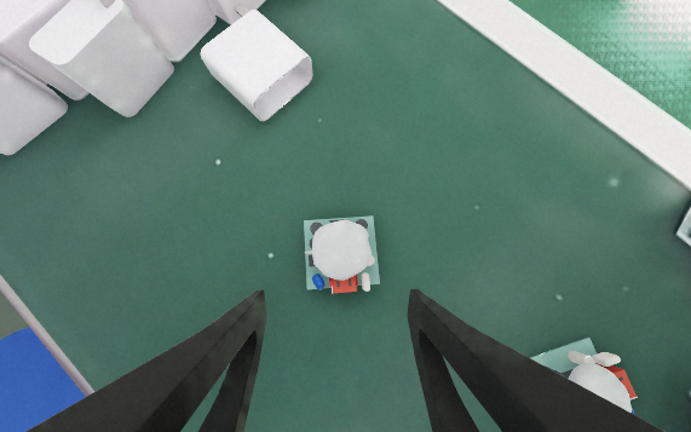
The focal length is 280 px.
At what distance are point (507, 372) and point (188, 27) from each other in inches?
10.02

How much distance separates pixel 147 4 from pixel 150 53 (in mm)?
27

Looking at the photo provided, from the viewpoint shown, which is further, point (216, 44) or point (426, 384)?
point (216, 44)

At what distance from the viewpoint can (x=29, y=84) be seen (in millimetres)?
165

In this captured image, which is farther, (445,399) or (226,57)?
(226,57)

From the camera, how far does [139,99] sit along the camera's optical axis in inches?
7.39

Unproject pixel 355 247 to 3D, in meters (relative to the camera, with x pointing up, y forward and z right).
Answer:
(-0.017, 0.160, 0.005)

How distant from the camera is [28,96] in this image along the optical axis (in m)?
0.167

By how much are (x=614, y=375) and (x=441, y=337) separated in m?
0.146

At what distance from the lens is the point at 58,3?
0.496ft

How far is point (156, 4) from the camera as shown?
16.5cm

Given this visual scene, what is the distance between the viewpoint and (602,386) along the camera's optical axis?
0.497 feet

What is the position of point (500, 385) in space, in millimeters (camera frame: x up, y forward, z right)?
(-32, 55, 30)

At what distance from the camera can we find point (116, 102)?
0.176 m

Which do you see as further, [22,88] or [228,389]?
[22,88]

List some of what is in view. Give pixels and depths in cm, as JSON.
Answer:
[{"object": "white charger casing", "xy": [113, 41], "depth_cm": 15.4}, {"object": "circuit board", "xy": [341, 248], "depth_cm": 15.9}]

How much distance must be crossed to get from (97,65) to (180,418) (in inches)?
7.59

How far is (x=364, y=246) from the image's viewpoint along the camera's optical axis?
161mm
